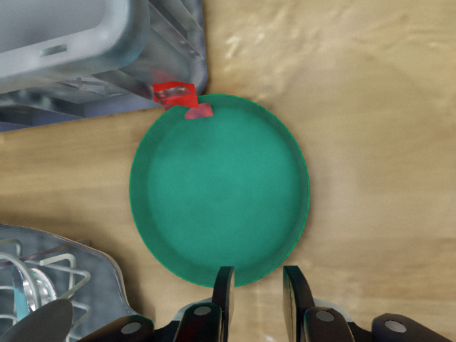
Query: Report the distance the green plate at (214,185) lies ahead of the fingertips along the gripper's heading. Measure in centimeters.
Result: 13.2 centimeters more.
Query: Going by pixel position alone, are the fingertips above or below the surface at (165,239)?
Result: The fingertips appear below the surface at (165,239) in the image.
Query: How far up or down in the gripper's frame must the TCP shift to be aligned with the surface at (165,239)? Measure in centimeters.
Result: It's 1.6 centimeters down in the gripper's frame.
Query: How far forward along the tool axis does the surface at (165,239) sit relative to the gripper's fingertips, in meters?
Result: 0.147 meters or so.
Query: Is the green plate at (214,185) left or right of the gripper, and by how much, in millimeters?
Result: Should be 42 millimeters to the left.
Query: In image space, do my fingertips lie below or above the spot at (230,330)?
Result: The fingertips appear above the spot at (230,330) in the photo.
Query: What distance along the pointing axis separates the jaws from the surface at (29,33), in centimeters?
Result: About 18.8 centimeters, forward only.
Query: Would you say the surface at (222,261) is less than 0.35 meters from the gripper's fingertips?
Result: yep
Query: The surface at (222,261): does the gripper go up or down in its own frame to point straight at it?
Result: Shift down.
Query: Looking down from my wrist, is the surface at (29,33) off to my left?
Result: yep
